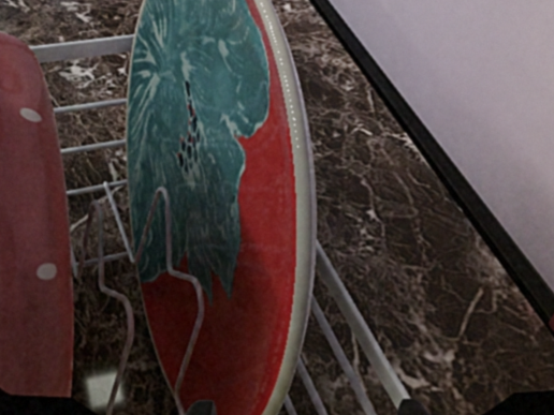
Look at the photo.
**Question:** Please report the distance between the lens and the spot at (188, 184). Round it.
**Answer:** Approx. 33 cm

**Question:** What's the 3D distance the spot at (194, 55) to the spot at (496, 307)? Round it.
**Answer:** Approx. 24 cm

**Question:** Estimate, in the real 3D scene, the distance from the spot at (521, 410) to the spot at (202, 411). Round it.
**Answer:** Approx. 9 cm

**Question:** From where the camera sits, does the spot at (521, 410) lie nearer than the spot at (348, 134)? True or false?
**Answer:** True

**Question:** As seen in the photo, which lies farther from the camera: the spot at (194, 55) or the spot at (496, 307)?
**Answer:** The spot at (496, 307)

